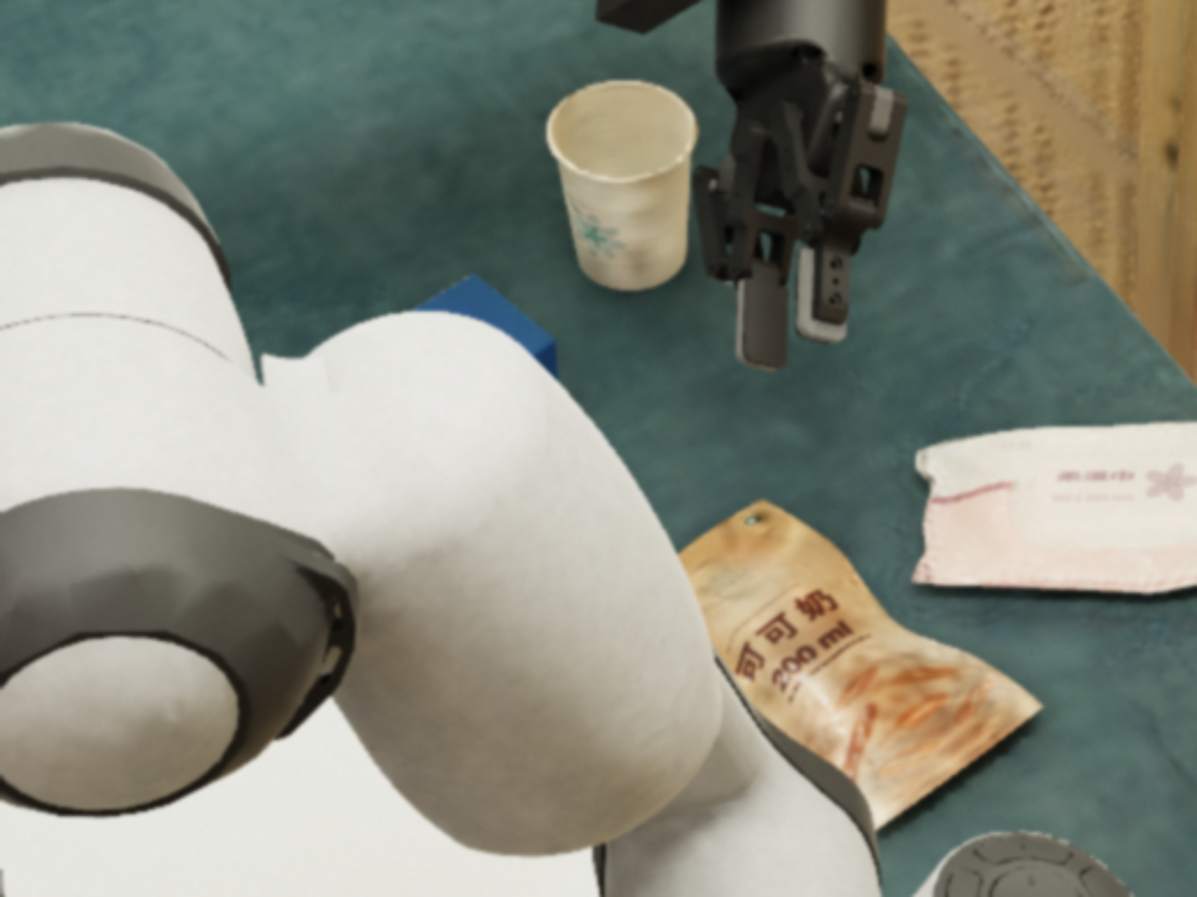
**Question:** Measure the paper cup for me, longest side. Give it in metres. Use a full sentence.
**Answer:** Based on the photo, the length of the paper cup is estimated at 0.10 m.

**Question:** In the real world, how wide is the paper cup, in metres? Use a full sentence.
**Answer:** The estimated width of the paper cup is 0.06 m.

